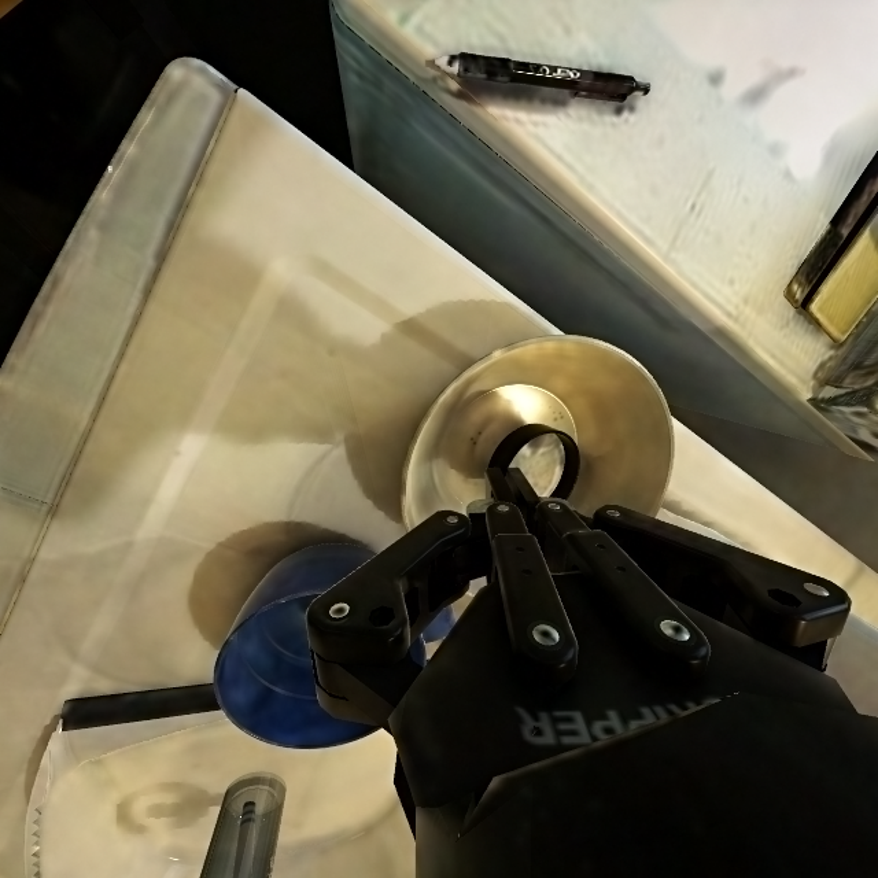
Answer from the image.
Which way and how far, horizontally and vertically, to line the fingers up with the black pen near <589, 84>? In inches, please. No need to be exact. Say it as you would aloud. -> Three inches right / nine inches up.
what's the forward distance to the black pen near <589, 84> from the fingertips along the approach axis
In inches, please. No need to be exact. Say it as you would aloud. -> Five inches.
